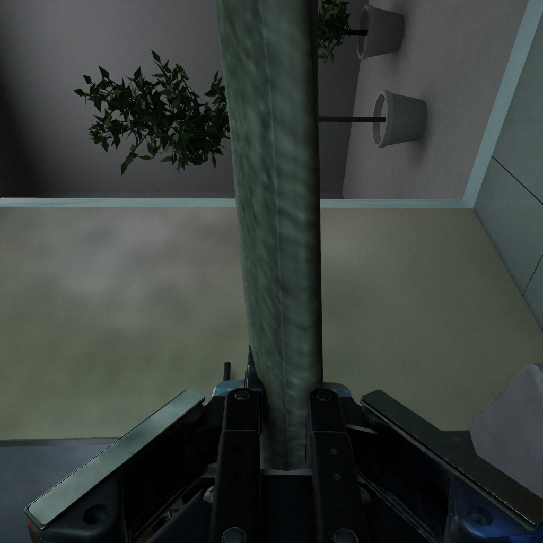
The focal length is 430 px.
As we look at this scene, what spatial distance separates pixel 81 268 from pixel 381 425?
1.47m

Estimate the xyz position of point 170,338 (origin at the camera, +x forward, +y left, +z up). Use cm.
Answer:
(126.3, 29.4, -19.4)

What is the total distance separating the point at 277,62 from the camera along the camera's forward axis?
0.360ft

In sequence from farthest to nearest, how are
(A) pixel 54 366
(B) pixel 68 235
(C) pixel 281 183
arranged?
1. (B) pixel 68 235
2. (A) pixel 54 366
3. (C) pixel 281 183

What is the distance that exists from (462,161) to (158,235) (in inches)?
50.75

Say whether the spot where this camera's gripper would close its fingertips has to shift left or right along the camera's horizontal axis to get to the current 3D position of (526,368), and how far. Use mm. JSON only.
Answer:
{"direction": "right", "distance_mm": 440}

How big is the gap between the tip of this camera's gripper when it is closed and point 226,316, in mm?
1139

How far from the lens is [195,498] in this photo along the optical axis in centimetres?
11.6

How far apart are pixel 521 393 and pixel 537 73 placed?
108.8 centimetres

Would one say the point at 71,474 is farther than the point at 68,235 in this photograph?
No

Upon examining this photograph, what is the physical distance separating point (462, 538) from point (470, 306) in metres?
1.40

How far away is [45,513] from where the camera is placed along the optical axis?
10.6cm

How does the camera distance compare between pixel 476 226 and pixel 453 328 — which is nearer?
pixel 453 328

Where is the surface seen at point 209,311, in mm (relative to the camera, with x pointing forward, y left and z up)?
(1336, 192, -122)

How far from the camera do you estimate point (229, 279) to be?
1.43 m

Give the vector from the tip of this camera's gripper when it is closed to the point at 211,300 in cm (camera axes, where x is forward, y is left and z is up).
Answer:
(116.8, 19.2, -5.0)

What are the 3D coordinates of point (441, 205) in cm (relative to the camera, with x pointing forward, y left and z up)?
(179.9, -70.4, 27.4)

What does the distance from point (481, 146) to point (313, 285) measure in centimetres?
180.1

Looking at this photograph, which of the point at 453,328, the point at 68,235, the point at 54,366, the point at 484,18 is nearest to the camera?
the point at 54,366

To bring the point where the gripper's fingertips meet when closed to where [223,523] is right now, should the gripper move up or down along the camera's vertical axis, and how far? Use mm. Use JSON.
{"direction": "down", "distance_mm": 17}

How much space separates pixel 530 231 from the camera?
4.553 ft

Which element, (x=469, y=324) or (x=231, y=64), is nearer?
(x=231, y=64)

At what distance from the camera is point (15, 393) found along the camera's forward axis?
3.703 ft

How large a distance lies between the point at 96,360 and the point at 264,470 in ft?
3.93

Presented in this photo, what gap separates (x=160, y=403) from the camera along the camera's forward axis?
1120 millimetres

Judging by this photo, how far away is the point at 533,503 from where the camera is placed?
0.354ft

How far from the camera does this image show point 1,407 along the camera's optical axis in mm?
1101
